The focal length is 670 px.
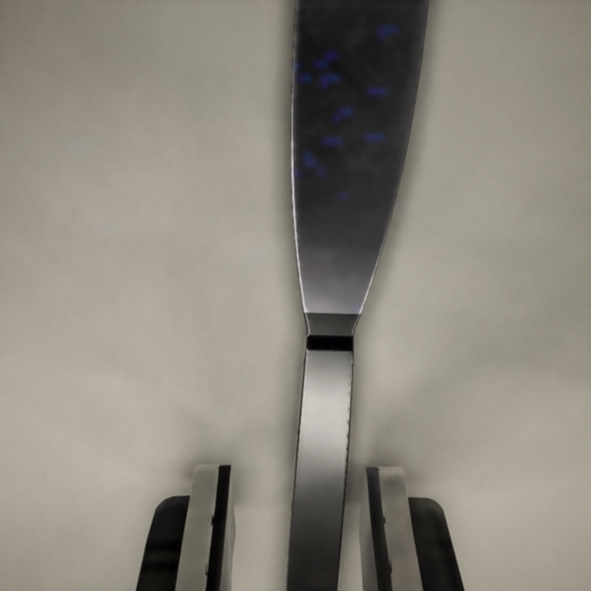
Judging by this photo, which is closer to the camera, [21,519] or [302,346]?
[302,346]

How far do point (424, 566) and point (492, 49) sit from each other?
8.2 centimetres

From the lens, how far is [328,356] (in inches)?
4.55

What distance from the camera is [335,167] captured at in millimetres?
99

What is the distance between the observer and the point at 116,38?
0.304ft

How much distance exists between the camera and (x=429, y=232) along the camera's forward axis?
4.23 inches

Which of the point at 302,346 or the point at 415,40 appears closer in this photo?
the point at 415,40

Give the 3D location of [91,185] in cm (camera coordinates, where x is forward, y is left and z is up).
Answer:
(10.4, 3.1, 1.7)

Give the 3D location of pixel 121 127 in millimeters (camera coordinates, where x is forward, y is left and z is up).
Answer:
(99, 26, 25)

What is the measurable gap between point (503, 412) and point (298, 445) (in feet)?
0.128

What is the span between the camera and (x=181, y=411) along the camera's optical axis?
12.7cm

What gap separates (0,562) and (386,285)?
108 mm

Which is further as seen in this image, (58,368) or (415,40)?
(58,368)

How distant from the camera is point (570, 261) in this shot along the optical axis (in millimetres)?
110

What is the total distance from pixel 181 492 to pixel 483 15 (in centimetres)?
10.4

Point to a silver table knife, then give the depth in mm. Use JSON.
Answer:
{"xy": [338, 262], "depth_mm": 107}

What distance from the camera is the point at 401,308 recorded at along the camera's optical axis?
0.377 ft

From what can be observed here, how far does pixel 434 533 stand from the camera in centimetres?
11.8
